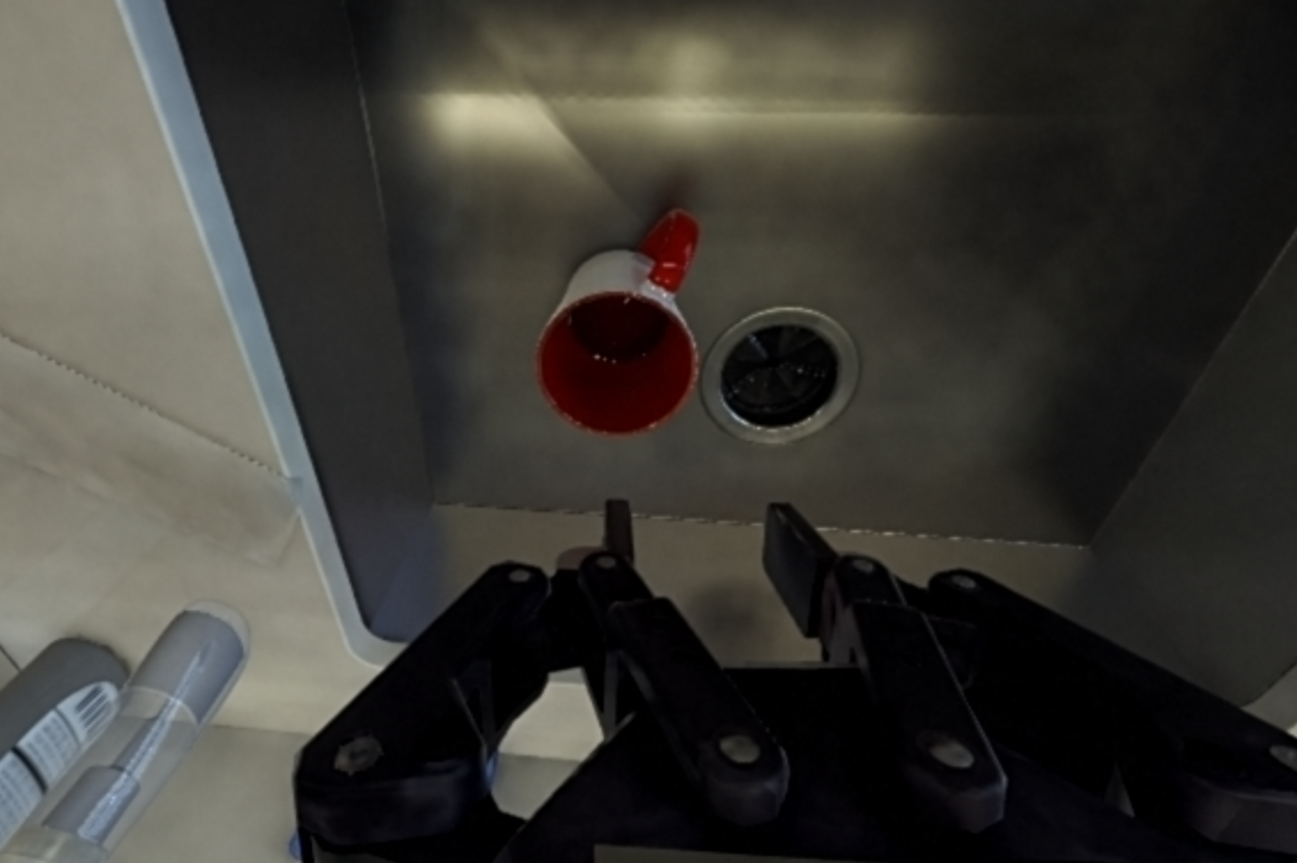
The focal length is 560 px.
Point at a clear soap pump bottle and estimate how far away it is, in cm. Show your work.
Position in the image: (118, 765)
Edge pixels: (110, 705), (183, 759)
Apparent size = sqrt((183 - 110)^2 + (759 - 705)^2) = 91 px
Physical size ≈ 4.7 cm
Depth = focal length * physical size / apparent size = 560 * 4.7 / 91 = 28.9 cm
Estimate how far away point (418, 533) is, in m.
0.472
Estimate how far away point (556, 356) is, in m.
0.341
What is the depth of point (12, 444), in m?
0.283
